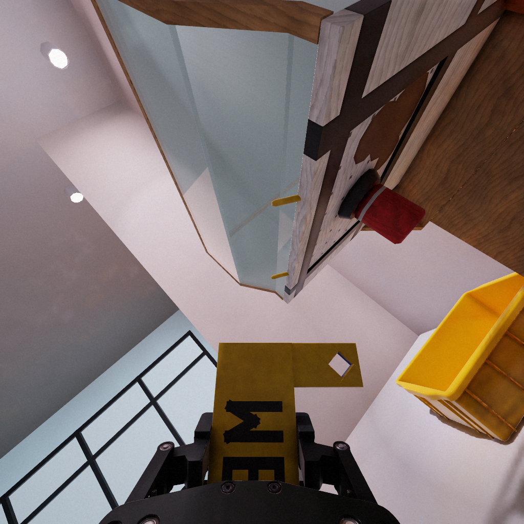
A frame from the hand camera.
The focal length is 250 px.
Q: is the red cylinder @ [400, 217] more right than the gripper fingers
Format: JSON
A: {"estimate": true}
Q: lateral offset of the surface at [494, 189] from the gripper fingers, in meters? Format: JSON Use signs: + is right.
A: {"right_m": 0.242}
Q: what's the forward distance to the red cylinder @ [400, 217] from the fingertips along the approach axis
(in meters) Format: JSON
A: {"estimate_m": 0.037}
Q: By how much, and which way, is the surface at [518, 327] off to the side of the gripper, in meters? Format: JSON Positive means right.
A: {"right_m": 0.332}
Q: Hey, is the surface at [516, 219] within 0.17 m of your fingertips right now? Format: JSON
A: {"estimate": false}
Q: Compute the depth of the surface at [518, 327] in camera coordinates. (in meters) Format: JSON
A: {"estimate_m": 0.315}
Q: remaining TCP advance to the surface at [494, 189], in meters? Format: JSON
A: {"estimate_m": 0.104}
